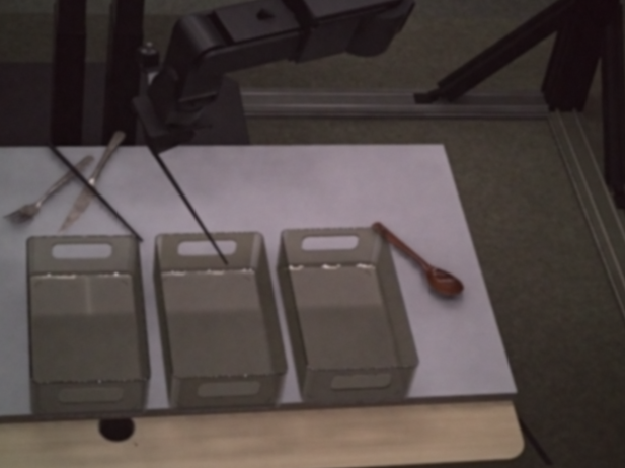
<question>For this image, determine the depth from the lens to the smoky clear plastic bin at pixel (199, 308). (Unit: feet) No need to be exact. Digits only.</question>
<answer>8</answer>
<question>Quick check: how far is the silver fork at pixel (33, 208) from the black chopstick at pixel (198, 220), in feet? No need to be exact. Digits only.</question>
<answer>1</answer>
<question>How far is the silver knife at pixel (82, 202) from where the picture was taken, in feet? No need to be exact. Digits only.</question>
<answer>8</answer>
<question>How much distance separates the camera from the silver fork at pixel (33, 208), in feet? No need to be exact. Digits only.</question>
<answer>8</answer>
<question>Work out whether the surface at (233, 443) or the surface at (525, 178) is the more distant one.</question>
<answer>surface at (525, 178)</answer>
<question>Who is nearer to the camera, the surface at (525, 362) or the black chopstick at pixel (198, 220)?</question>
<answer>black chopstick at pixel (198, 220)</answer>
